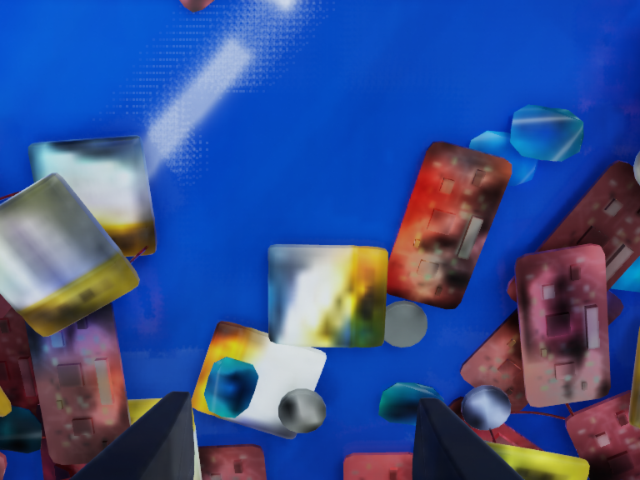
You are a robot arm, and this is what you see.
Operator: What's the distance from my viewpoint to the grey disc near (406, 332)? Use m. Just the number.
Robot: 0.16
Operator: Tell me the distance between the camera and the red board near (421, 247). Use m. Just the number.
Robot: 0.16
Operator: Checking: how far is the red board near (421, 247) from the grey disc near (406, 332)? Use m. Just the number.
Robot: 0.02
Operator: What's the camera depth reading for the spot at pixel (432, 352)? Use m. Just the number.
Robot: 0.17
